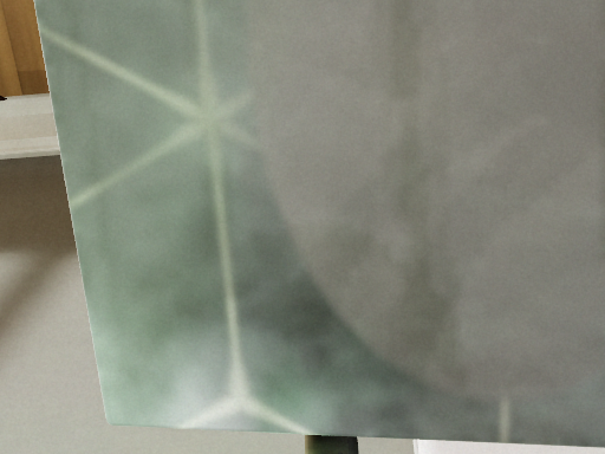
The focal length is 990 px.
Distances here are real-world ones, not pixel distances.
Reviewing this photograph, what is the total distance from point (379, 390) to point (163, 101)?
49 mm

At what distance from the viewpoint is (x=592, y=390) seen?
0.425 ft

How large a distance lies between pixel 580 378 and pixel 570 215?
24mm

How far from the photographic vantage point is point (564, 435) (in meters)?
0.133

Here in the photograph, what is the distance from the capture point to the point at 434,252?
12.5 centimetres

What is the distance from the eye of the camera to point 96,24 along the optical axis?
118 millimetres

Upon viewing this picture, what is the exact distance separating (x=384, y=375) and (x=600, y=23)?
0.177ft

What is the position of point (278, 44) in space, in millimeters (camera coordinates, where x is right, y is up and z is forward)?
(-3, 21, 116)

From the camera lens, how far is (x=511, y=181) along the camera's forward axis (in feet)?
0.390

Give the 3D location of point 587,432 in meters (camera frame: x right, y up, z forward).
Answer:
(0.038, -0.027, 0.132)

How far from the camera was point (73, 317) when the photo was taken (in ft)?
2.181

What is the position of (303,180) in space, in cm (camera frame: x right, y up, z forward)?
(0.0, 0.6, 12.3)

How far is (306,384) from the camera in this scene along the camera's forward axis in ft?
0.447

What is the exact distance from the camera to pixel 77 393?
579 mm

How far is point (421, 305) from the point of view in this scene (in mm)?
128

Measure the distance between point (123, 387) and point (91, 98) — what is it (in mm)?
43

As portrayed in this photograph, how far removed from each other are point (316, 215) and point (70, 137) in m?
0.033
